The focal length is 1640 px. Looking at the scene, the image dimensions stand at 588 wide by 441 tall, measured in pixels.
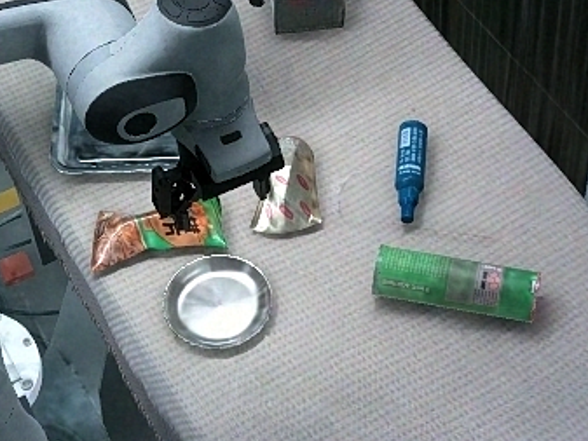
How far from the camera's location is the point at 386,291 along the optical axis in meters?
2.069

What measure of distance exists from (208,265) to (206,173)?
1.652 ft

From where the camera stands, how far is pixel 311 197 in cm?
217.8

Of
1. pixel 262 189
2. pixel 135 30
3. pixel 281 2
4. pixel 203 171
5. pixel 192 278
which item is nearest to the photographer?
pixel 135 30

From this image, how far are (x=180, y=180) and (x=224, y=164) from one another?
5.92 inches

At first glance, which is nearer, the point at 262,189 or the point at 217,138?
the point at 217,138

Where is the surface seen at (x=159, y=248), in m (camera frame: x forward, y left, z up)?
(2.140, 0.175, -0.036)

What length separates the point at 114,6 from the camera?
1597mm

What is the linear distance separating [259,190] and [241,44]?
0.879 feet

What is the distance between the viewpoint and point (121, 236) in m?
2.138

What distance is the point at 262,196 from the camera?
1.812 metres

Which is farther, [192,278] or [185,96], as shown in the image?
[192,278]

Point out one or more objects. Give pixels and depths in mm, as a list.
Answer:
- silver plate (231, 314): 2098 mm
- blue bottle (405, 164): 2176 mm
- open box (309, 18): 2343 mm
- green chip can (451, 290): 2045 mm

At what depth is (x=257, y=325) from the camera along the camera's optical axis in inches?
82.00

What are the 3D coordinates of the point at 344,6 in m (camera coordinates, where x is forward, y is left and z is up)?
(2.330, -0.072, 0.304)

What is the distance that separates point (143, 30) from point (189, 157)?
19.3 centimetres

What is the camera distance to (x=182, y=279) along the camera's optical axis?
6.969 feet

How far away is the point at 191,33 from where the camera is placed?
60.07 inches
